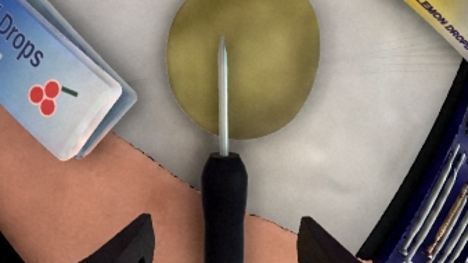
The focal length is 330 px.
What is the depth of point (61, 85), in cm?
11.2
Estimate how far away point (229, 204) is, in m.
0.133
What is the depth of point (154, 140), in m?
0.151
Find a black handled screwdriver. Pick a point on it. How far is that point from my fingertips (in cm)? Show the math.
Where the fingertips would meet: pixel (225, 229), depth: about 10.7 cm
Black handled screwdriver: pixel (226, 236), depth: about 13.5 cm
Ahead = object depth - fingertip depth = 13.5 - 10.7 = 2.8 cm
Right of the fingertips: about 0.0 cm
Down from the fingertips: about 1.4 cm
Total distance = sqrt(ahead^2 + right^2 + down^2) = sqrt(2.8^2 + 0.0^2 + 1.4^2) = 3.1 cm
